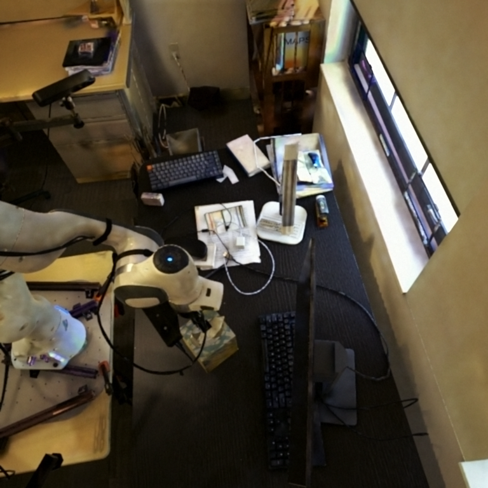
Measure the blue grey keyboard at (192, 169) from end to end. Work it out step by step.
Real size ≈ 30.2 cm
Opposite edges: (149, 180), (220, 163)
Size in the image = √((220 − 149)² + (180 − 163)²) = 73 px
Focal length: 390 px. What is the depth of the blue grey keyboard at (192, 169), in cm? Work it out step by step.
Depth = focal length × real size / size in the image = 390 × 30.2 / 73 = 161.3 cm
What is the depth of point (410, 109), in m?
1.219
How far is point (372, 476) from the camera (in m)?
1.034
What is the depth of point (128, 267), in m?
0.803
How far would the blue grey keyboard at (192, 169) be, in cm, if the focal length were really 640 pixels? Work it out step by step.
Depth = focal length × real size / size in the image = 640 × 30.2 / 73 = 264.8 cm
